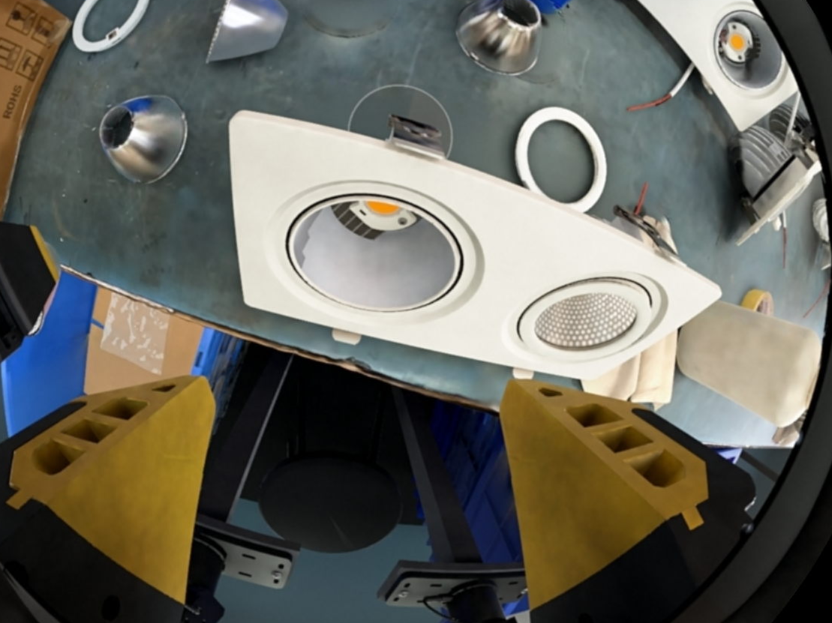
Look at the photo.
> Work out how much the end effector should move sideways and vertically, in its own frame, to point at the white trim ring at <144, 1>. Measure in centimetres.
19.0 centimeters to the left; 19.4 centimeters up
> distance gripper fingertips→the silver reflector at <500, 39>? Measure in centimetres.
25.8 centimeters
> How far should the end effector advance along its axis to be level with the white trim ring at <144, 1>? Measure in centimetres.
22.7 centimeters
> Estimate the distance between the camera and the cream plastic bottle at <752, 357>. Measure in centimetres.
19.0 centimeters
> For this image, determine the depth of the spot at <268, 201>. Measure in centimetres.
15.3 centimeters
